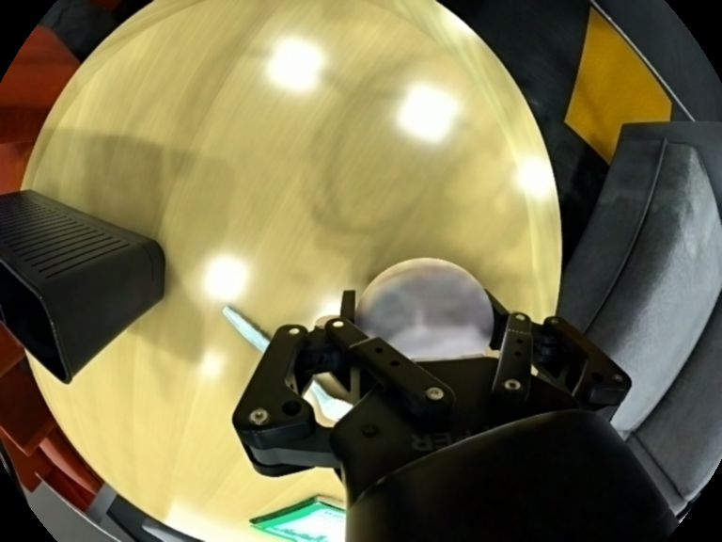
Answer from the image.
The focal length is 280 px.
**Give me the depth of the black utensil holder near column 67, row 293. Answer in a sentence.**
By my estimate, the black utensil holder near column 67, row 293 is 84 mm from the camera.

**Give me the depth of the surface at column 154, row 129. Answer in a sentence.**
By my estimate, the surface at column 154, row 129 is 145 mm from the camera.

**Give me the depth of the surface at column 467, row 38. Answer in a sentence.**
By my estimate, the surface at column 467, row 38 is 130 mm from the camera.

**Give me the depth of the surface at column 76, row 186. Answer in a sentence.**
By my estimate, the surface at column 76, row 186 is 153 mm from the camera.

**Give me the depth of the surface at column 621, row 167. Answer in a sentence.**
By my estimate, the surface at column 621, row 167 is 456 mm from the camera.

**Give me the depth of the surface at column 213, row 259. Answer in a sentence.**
By my estimate, the surface at column 213, row 259 is 179 mm from the camera.

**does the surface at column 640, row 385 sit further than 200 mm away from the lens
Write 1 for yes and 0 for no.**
1

